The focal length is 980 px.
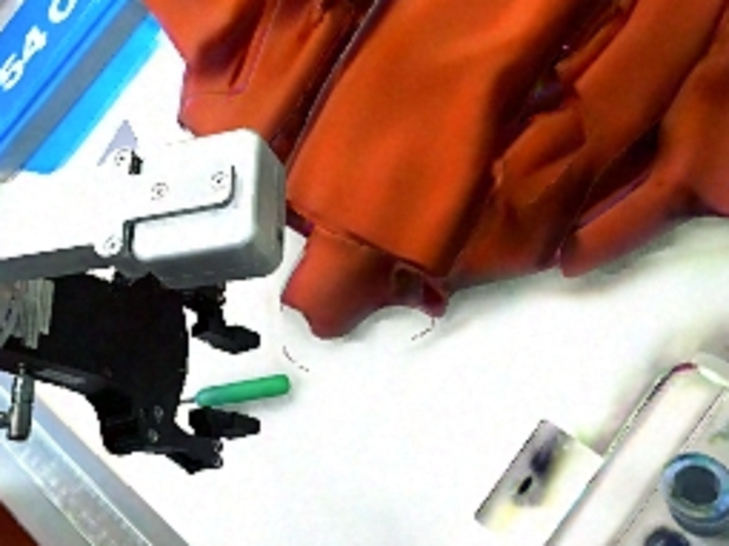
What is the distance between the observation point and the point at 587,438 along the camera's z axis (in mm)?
504

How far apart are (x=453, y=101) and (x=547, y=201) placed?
0.238 feet

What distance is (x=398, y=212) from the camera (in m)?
0.520

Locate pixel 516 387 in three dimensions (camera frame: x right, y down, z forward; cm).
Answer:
(7.7, 5.8, 52.3)

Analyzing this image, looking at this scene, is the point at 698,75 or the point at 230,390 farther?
the point at 230,390

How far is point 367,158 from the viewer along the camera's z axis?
1.741ft

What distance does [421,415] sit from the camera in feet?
1.748

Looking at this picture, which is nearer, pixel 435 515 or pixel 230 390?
pixel 435 515

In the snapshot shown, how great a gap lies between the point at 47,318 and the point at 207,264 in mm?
123

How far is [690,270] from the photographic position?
0.517 metres

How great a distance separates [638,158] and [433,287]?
128 millimetres

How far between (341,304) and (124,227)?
27.0 centimetres

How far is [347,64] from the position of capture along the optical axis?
1.838 ft

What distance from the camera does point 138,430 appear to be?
0.406m

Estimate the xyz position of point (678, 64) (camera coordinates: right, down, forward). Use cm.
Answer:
(15.8, -10.7, 51.4)

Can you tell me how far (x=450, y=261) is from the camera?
51.9cm
